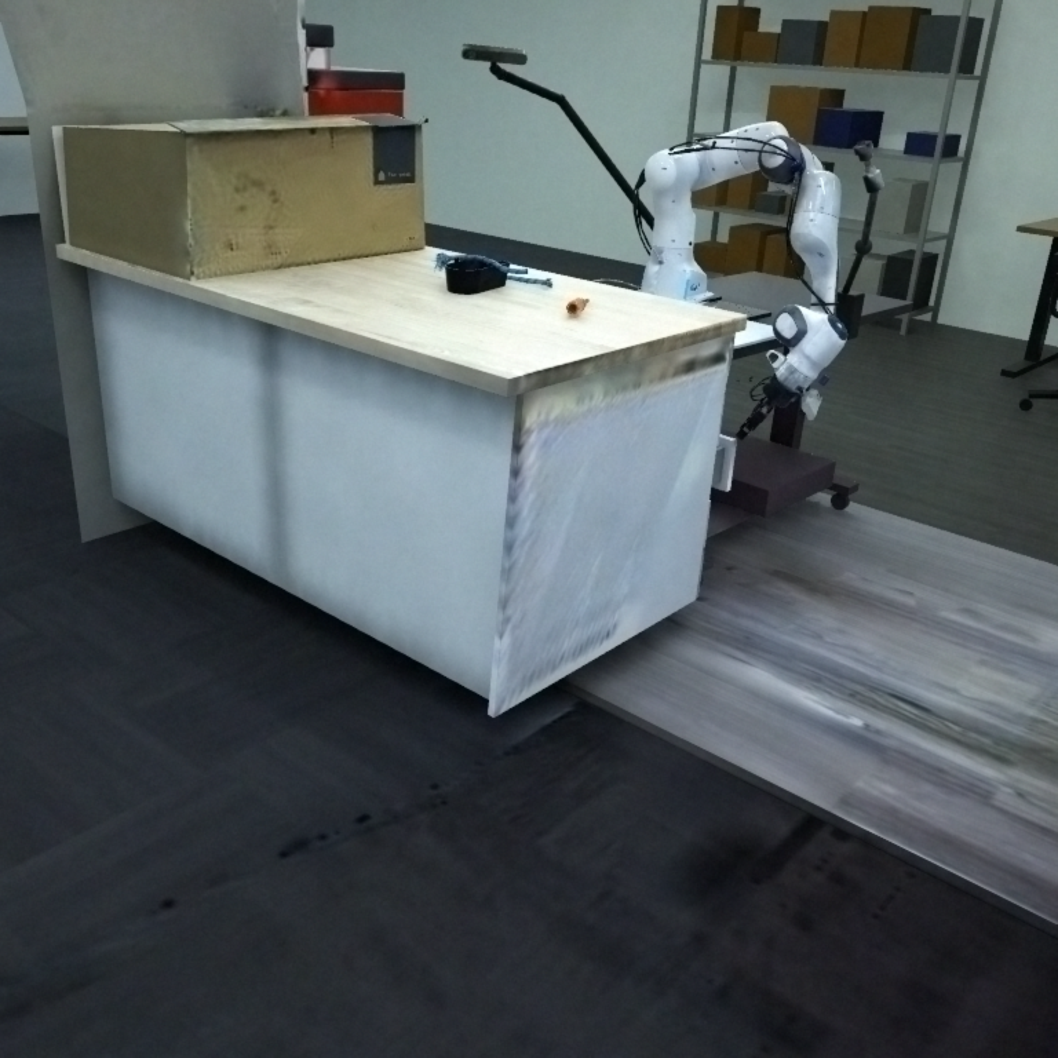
Input: How long is the brown cardboard box located at [314, 214] at its longest point? Answer in feet. Round it. Leave out the unit.
Output: 3
Input: Let's figure out how wide the brown cardboard box located at [314, 214] is. Answer in feet. Round it. Leave out the unit.
Output: 1
